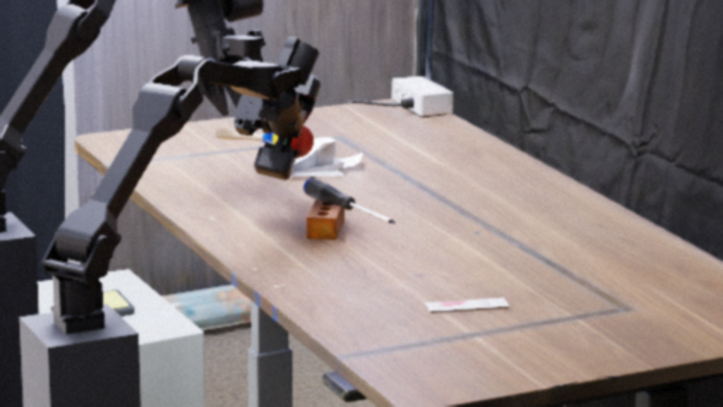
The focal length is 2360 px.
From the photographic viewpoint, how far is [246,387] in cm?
558.6

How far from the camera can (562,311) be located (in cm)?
357.9

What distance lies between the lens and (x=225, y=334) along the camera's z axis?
592.5 cm

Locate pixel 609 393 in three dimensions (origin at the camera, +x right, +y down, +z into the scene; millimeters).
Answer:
(355, 272, 3382)

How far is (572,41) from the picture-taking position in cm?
441.3

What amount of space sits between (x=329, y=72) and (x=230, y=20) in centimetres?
188.6

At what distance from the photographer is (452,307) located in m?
3.582

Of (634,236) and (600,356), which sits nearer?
(600,356)

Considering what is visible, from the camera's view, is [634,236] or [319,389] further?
[319,389]

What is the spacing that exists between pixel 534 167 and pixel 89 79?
176.0 centimetres

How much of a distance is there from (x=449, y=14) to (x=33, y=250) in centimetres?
119.1

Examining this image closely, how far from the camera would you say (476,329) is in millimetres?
3503

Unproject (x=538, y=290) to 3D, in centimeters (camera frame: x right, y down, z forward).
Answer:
(27.6, 13.5, 366.9)

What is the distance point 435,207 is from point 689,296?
58.6 centimetres

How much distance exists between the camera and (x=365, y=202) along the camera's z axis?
13.429 feet

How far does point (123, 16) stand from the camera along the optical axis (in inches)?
225.65

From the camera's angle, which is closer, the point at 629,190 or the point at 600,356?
the point at 600,356
